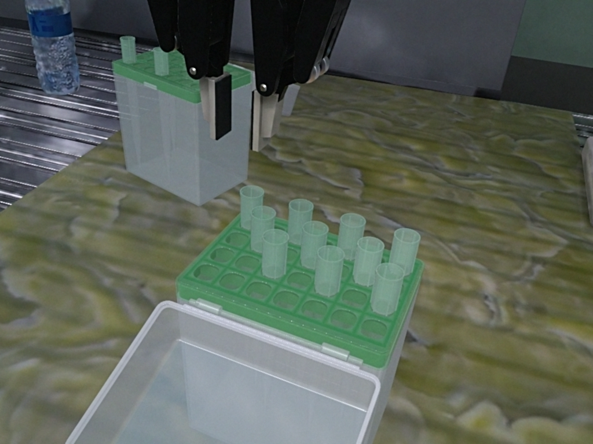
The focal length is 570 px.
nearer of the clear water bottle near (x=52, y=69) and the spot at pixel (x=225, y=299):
the spot at pixel (x=225, y=299)
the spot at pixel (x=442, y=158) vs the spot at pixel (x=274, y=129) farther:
the spot at pixel (x=442, y=158)
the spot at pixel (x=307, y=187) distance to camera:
67.1 centimetres
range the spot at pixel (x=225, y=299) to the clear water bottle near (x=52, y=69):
65.2 centimetres
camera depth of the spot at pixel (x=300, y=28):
27.7 centimetres
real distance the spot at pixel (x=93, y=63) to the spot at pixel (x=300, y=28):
79.4 centimetres
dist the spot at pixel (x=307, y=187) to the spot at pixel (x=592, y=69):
99.3 centimetres
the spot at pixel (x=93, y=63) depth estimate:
96.9 centimetres
